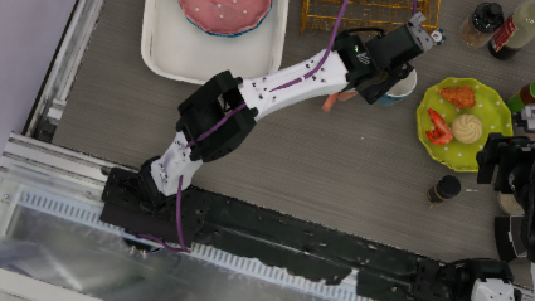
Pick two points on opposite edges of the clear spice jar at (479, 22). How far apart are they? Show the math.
Actual size: about 6.5 cm
Opposite edges: (470, 13), (493, 35)
Size in the image = sqrt((493 - 470)^2 + (35 - 13)^2) = 32 px
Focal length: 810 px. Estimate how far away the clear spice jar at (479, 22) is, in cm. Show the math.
Depth = focal length * actual size / size in the image = 810 * 6.5 / 32 = 164.5 cm
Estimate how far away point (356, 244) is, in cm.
157.3
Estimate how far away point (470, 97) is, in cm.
163.4
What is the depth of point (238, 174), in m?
1.60
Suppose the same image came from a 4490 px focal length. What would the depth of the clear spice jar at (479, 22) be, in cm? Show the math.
Depth = focal length * actual size / size in the image = 4490 * 6.5 / 32 = 912.0 cm
